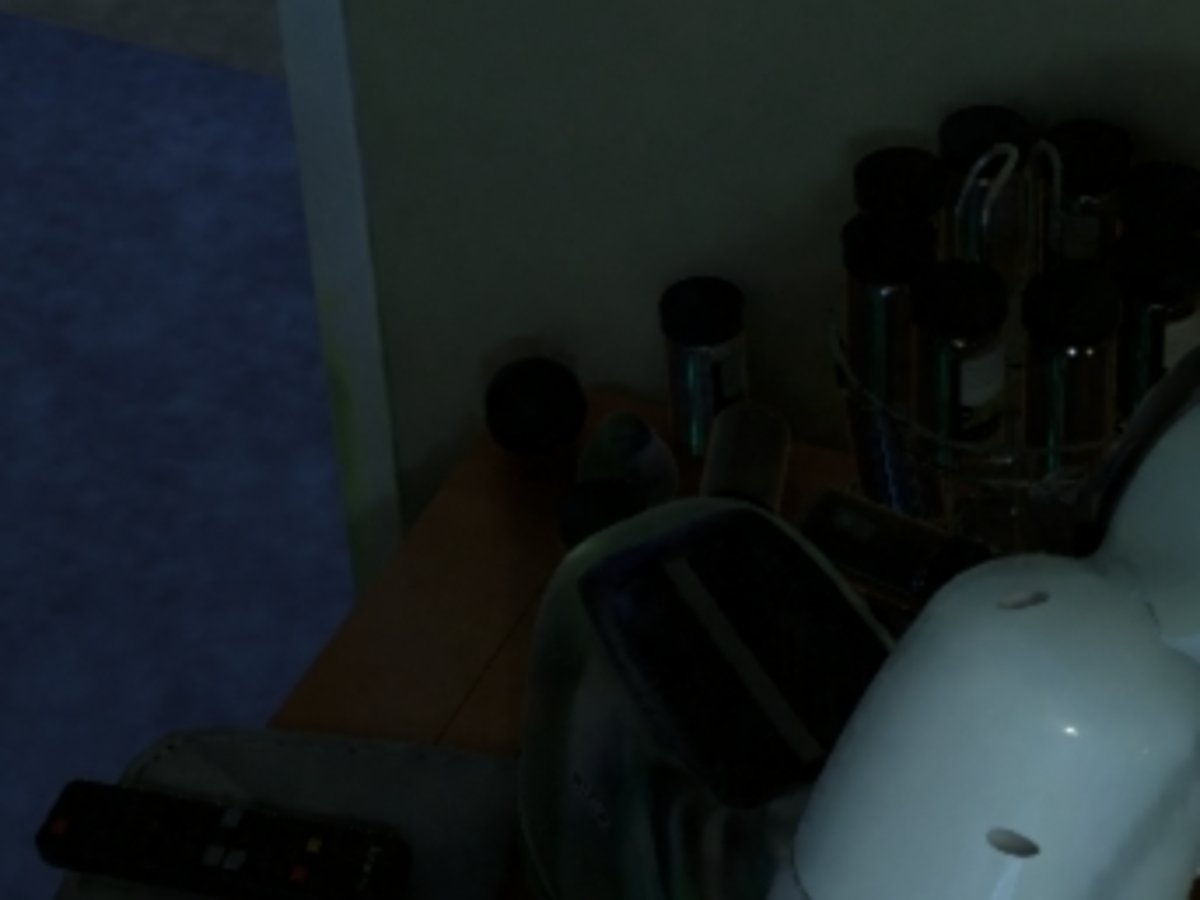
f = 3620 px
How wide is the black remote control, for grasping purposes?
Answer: 0.04 m
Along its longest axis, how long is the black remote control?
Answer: 0.18 m
